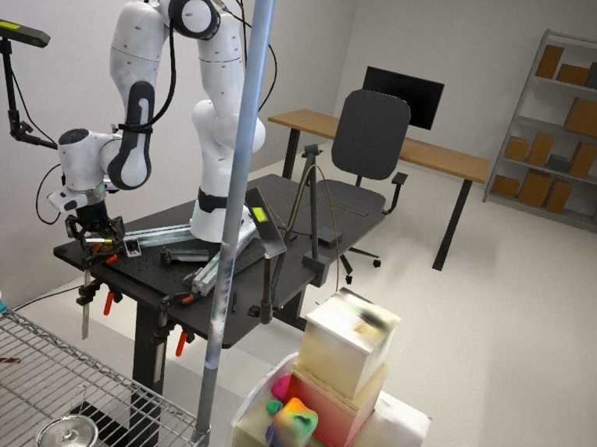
**Question:** Now determine: the cream box at x=330, y=352 or the surface at x=223, y=99, which is farther from the camera?
**Answer:** The surface at x=223, y=99

**Question:** What's the length of the vector from the surface at x=151, y=331 to the cream box at x=330, y=352?
**Answer:** 0.75m

**Question:** Depth estimate for the rainbow soft toy at x=296, y=430, please.
**Answer:** 0.71m

**Question:** Depth comparison between the surface at x=151, y=331 and the surface at x=167, y=224: which is farther?
**Answer:** The surface at x=167, y=224

**Question:** Depth to the surface at x=303, y=218, please.
**Answer:** 1.87m

